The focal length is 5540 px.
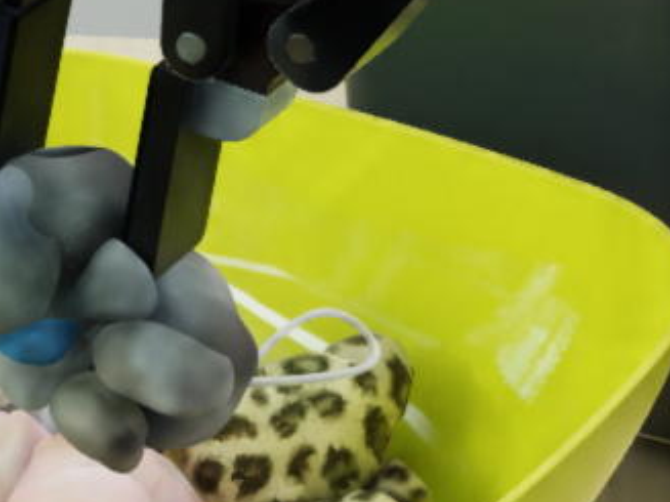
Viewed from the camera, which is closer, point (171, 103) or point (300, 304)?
point (171, 103)

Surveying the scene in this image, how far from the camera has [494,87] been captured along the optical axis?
3.745 ft

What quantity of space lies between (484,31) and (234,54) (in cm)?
24.7

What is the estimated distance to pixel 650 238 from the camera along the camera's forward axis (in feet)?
3.545

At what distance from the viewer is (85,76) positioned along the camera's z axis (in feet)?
3.750

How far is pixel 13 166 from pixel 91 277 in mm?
24

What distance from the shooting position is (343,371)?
95.3cm

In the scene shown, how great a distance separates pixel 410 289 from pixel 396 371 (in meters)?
0.029

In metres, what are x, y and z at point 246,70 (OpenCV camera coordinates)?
(-0.014, -0.029, 0.894)

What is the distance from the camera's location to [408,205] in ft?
3.663

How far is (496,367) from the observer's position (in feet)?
3.628

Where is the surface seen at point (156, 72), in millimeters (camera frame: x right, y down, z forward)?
(-29, -29, 897)

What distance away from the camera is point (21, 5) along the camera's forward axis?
2.976ft

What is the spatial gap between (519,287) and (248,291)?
0.062 m

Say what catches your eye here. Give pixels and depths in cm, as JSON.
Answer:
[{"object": "grey plush toy", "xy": [56, 330], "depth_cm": 90.7}]

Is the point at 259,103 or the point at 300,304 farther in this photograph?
the point at 300,304

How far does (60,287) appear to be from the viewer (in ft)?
2.987
